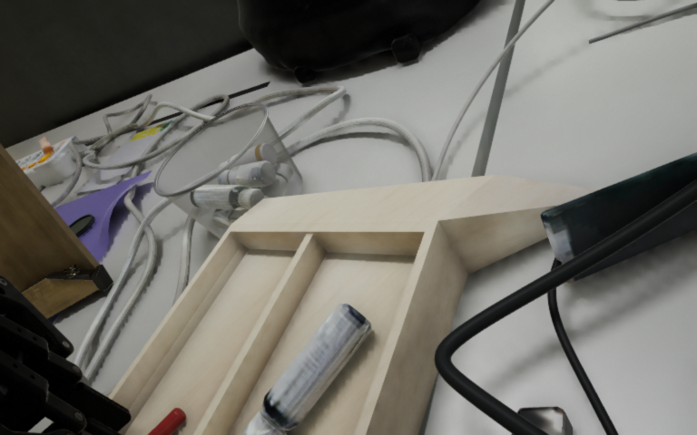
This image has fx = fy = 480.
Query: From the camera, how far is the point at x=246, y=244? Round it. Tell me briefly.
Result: I'd estimate 0.36 meters.
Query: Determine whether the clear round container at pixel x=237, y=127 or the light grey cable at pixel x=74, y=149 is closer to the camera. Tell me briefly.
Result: The clear round container is closer to the camera.
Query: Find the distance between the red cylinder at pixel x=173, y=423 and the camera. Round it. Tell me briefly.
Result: About 0.27 meters.
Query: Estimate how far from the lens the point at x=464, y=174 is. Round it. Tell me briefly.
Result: Maybe 0.34 meters.
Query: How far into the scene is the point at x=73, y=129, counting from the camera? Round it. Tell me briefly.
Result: Estimated at 1.13 meters.
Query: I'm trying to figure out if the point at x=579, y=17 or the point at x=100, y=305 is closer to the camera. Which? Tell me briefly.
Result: The point at x=579, y=17.
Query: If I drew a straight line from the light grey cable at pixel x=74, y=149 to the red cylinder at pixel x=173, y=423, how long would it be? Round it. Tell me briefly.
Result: Estimated: 0.64 meters.
